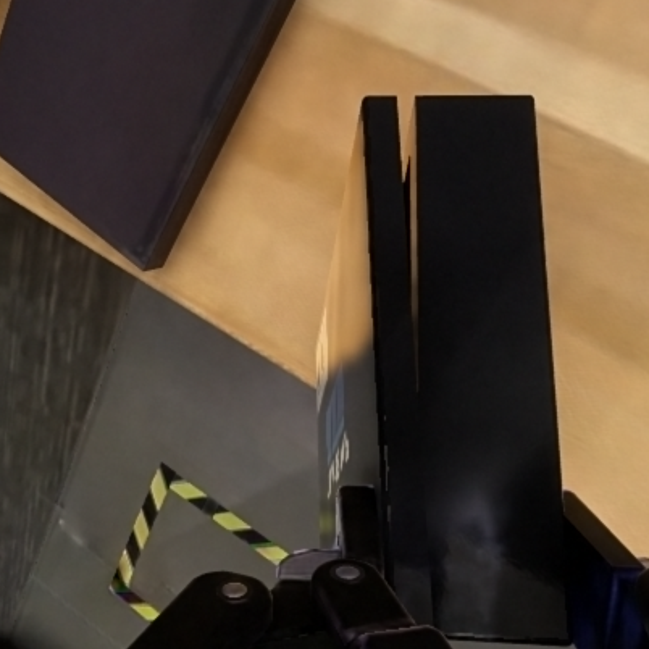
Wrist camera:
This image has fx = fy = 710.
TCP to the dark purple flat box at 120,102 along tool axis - 10.4 in.
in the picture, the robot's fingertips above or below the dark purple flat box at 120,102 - Below.
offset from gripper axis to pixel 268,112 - Left: 2.0 in and up: 4.4 in.
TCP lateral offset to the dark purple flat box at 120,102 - Left: 5.3 in.
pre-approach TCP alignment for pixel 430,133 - Left: 0.1 in and up: 3.4 in.
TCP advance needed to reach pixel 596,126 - 7.3 in.
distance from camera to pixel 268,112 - 14.7 in.
